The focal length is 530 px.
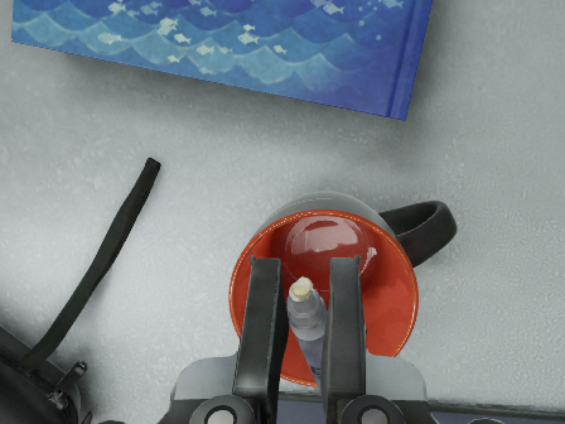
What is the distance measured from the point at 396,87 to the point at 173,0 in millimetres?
121

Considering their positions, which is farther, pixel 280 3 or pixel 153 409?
pixel 153 409

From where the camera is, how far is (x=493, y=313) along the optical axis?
1.090 ft

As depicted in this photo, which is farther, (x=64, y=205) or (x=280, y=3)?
(x=64, y=205)

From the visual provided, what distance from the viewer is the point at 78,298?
34.1cm

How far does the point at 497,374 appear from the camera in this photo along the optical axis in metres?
0.342

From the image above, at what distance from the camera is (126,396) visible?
0.371m

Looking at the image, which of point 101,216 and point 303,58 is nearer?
point 303,58

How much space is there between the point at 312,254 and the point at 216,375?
0.699 ft

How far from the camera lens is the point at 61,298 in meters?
0.357

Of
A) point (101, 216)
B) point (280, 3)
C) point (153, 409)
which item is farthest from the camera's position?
point (153, 409)

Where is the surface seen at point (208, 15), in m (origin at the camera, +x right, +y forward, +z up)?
(-0.037, 0.272, 0.099)

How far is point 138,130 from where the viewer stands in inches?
12.81

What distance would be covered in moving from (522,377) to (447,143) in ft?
0.539

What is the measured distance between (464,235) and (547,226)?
0.167 ft

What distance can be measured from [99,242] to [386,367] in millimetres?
272

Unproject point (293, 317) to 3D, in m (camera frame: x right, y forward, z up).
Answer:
(0.003, 0.132, -0.026)

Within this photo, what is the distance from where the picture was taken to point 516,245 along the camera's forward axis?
1.050 ft

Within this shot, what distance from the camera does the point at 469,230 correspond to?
32.1 centimetres

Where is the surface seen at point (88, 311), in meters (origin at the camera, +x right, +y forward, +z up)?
(-0.123, 0.358, -0.063)

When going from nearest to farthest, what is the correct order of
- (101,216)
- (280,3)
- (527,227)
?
(280,3), (527,227), (101,216)

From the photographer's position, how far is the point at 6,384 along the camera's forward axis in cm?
32.3

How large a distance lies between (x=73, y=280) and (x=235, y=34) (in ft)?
0.623
